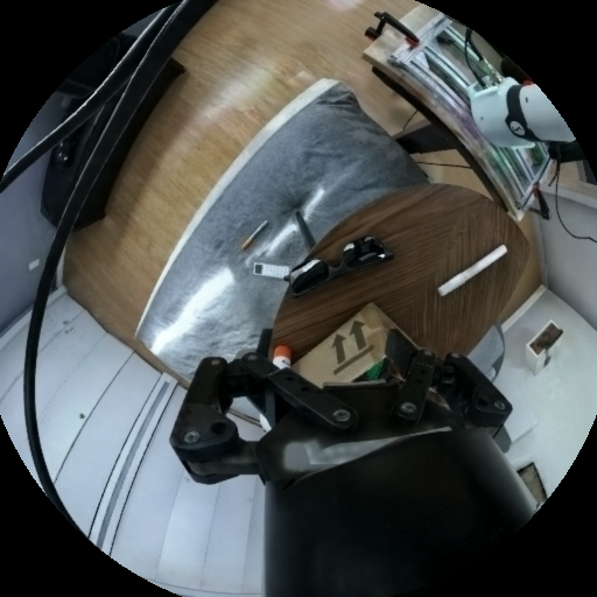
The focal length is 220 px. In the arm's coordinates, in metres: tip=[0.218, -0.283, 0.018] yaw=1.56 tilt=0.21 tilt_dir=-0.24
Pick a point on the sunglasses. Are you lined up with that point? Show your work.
Sunglasses: at (364, 252)
Spot straight below the gripper: (321, 278)
Offset right in the picture ~ 0.050 m
Offset up in the picture ~ 0.036 m
Picture right, in the arm's axes = (cos(yaw), sin(yaw)) = (cos(1.56), sin(1.56)) = (0.011, 1.000)
Picture up, in the arm's axes = (-sin(yaw), cos(yaw)) = (-1.000, 0.011)
Move = offset right * picture right + offset up * picture up = 0.050 * (0.011, 1.000) + 0.036 * (-1.000, 0.011) = (-0.035, 0.050) m
New position = tip + move = (0.218, -0.283) + (-0.035, 0.050) = (0.183, -0.233) m
Distance to move = sqrt((-0.035)**2 + 0.050**2) = 0.061 m
Lined up (within 0.02 m)? 0.061 >= 0.02, so no
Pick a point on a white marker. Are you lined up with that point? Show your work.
White marker: at (473, 271)
Spot straight below the gripper: (321, 278)
Offset right in the picture ~ 0.236 m
Offset up in the picture ~ 0.028 m
Picture right, in the arm's axes = (cos(yaw), sin(yaw)) = (cos(1.56), sin(1.56)) = (0.011, 1.000)
Picture up, in the arm's axes = (-sin(yaw), cos(yaw)) = (-1.000, 0.011)
Move = offset right * picture right + offset up * picture up = 0.236 * (0.011, 1.000) + 0.028 * (-1.000, 0.011) = (-0.025, 0.236) m
New position = tip + move = (0.218, -0.283) + (-0.025, 0.236) = (0.193, -0.047) m
Distance to move = sqrt((-0.025)**2 + 0.236**2) = 0.237 m
Lined up (within 0.02 m)? 0.237 >= 0.02, so no
